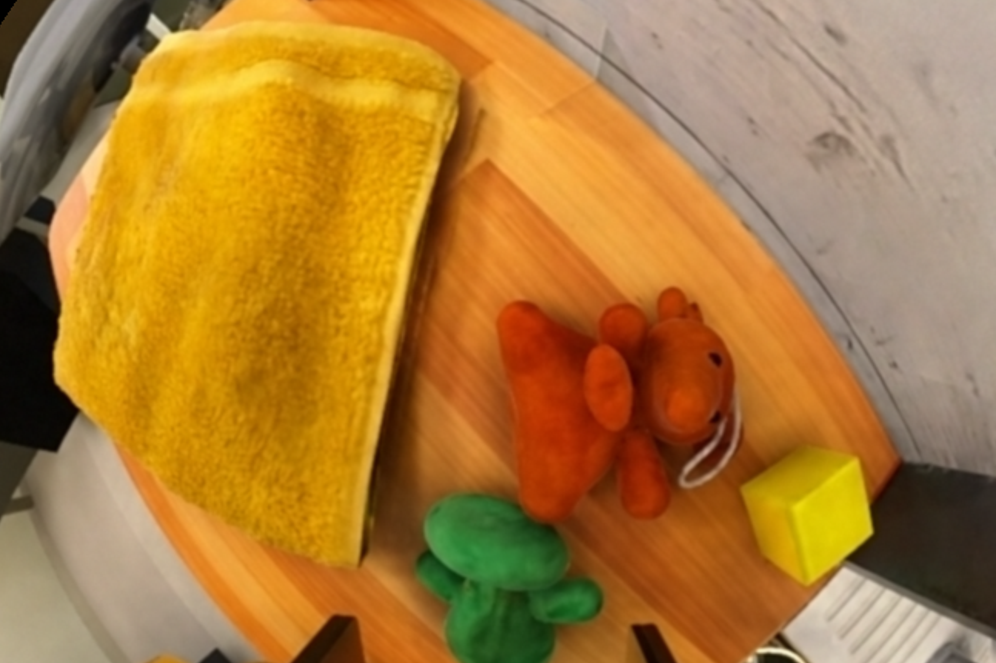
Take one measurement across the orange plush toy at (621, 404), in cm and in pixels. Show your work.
Physical span ≈ 5.9 cm
Edges: (509, 420), (737, 389)
Apparent span = √((737 − 509)² + (420 − 389)²) = 230 px
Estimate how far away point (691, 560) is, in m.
0.121
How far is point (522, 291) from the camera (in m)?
0.126
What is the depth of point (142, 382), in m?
0.105
